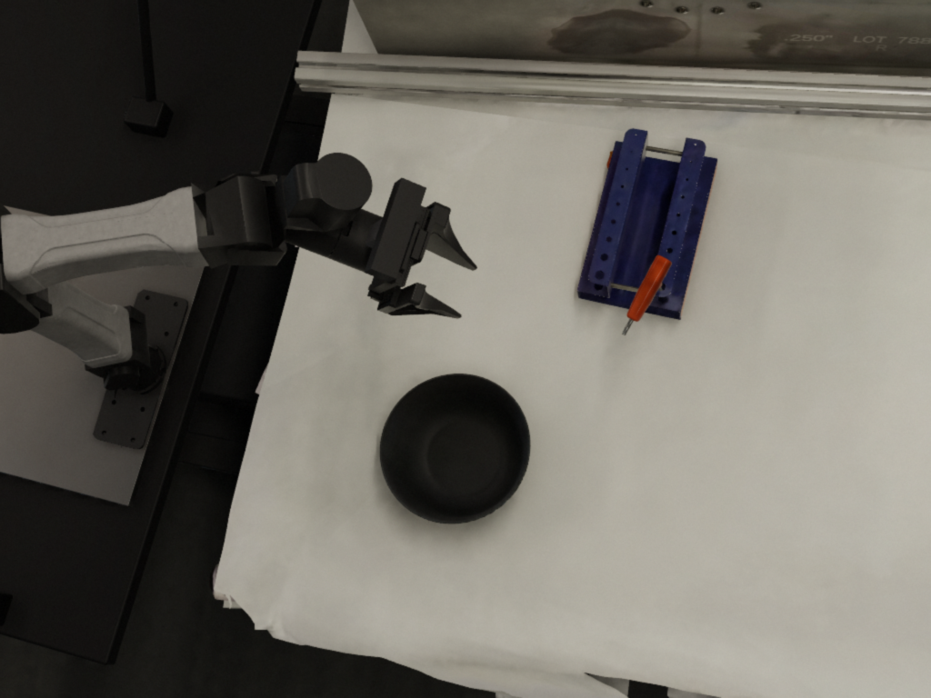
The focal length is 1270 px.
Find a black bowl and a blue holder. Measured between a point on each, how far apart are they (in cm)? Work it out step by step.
Black bowl: pixel (442, 438), depth: about 148.0 cm
Blue holder: pixel (622, 238), depth: about 144.5 cm
Gap across the image: about 30.8 cm
Depth gap = 148.0 - 144.5 = 3.5 cm
Straight-line distance = sqrt(gap across the image^2 + depth gap^2) = sqrt(30.8^2 + 3.5^2) = 31.0 cm
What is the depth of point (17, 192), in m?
1.714
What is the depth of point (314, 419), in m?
1.509
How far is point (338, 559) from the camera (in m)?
1.425
